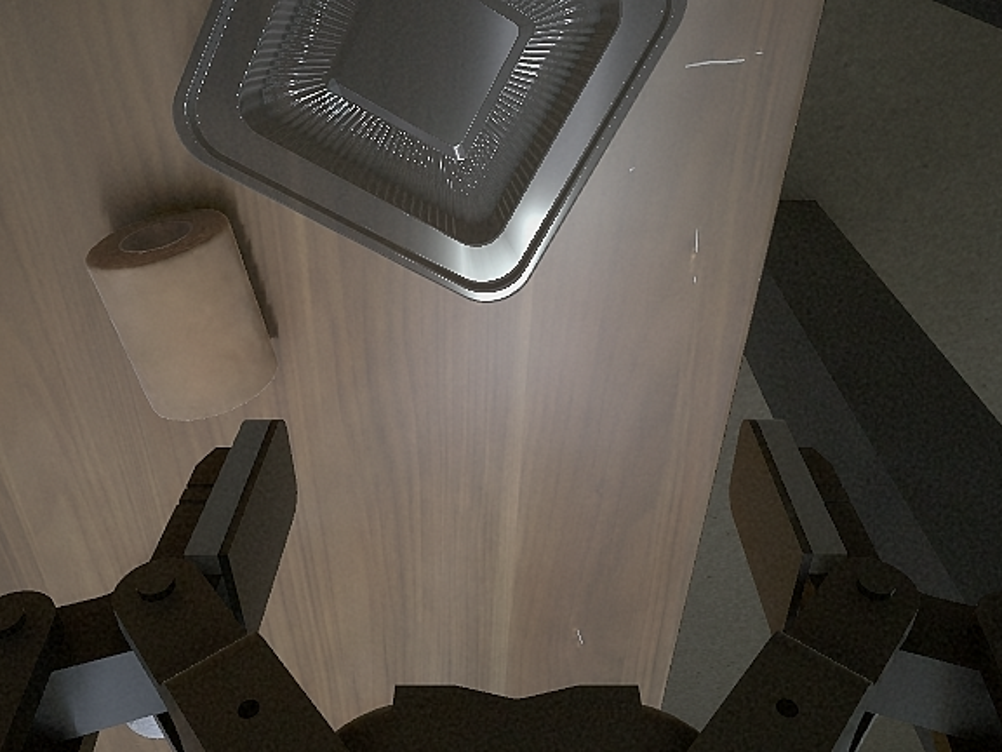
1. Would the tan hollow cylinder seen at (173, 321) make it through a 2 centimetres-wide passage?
No
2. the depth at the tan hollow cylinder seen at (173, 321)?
I'd say 13.6 inches.
